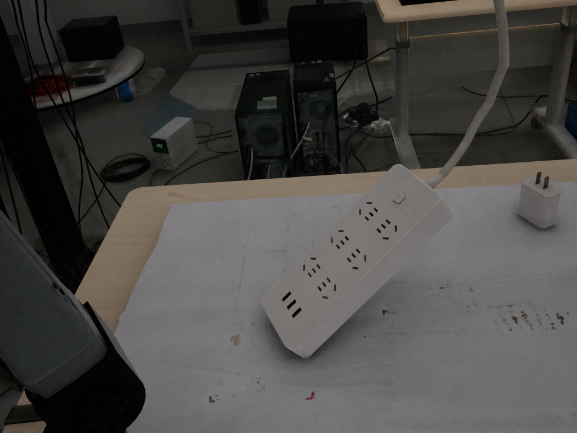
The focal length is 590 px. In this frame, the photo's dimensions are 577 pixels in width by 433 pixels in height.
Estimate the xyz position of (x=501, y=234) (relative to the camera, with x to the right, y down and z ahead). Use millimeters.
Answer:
(268, 23, 737)

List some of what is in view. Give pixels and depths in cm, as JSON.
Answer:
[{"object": "white usb charger plug", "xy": [544, 208], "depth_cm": 72.0}, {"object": "white power strip cord", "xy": [451, 161], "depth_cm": 59.5}]

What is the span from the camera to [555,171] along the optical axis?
2.885 feet

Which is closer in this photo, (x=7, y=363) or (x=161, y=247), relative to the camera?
(x=7, y=363)

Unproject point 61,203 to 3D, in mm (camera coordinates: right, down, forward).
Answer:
(-661, -38, 1707)

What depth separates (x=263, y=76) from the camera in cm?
218.7

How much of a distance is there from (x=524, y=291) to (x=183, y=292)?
391 millimetres

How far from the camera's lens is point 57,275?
1576mm

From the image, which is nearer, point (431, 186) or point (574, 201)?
point (431, 186)

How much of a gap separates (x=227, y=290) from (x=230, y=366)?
121 millimetres

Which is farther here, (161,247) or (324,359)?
(161,247)

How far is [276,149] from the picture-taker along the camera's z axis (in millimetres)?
1987

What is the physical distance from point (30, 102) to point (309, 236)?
1.12 m

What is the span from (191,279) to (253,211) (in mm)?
160

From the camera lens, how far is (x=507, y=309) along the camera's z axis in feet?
2.07

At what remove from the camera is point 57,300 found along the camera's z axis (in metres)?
0.37

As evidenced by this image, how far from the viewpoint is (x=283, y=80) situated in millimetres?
2139

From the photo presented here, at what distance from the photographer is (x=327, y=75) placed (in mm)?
2152
